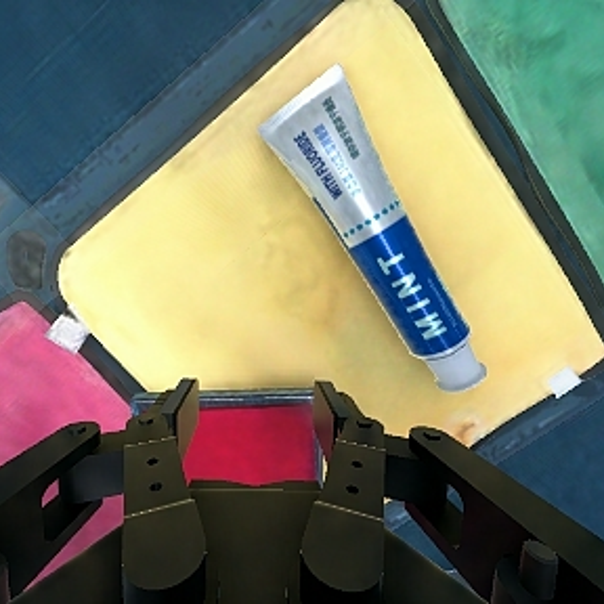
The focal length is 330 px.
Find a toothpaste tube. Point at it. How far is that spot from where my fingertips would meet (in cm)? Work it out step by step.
Where the fingertips would meet: pixel (255, 405), depth ≈ 14.5 cm
Toothpaste tube: pixel (353, 202), depth ≈ 17.8 cm
Forward = object depth - fingertip depth = 17.8 - 14.5 = 3.3 cm
Right of the fingertips ≈ 5.3 cm
Down from the fingertips ≈ -9.9 cm
Straight-line distance = sqrt(forward^2 + right^2 + down^2) = sqrt(3.3^2 + 5.3^2 + (-9.9)^2) = 11.7 cm
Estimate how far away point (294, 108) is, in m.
0.185
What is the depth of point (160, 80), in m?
0.198
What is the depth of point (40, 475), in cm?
7.6
